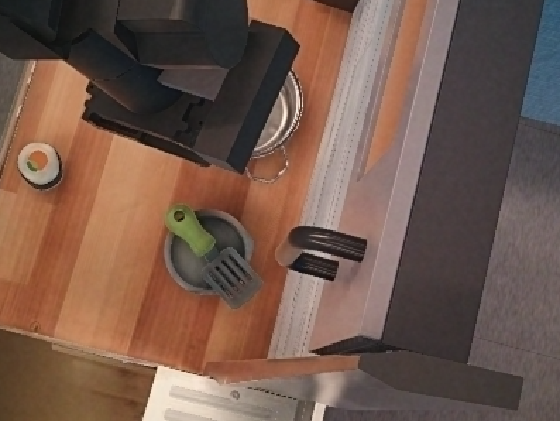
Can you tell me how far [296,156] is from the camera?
2.982ft

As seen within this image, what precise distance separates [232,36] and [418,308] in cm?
27.2

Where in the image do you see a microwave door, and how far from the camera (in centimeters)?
[392,173], 41.8 centimeters

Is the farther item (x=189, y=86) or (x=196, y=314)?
(x=196, y=314)

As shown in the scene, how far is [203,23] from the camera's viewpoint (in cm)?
59.2

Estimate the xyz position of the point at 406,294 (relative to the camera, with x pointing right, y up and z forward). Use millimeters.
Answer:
(47, -31, 402)

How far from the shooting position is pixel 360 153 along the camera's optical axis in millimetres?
537

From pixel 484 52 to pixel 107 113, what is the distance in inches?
14.37

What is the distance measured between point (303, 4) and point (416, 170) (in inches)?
21.54

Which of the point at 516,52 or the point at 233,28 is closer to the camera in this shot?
the point at 516,52

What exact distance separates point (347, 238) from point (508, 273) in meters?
1.061

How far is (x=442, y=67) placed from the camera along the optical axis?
1.374ft

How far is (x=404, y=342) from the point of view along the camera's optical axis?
0.399 meters

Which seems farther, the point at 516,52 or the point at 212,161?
the point at 212,161

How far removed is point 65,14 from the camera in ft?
2.001

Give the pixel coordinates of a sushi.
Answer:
[44,161]

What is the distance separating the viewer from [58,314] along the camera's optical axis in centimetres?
86.6

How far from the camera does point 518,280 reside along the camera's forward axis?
1454 mm

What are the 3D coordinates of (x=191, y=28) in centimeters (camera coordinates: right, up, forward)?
(-4.8, 9.9, 59.1)
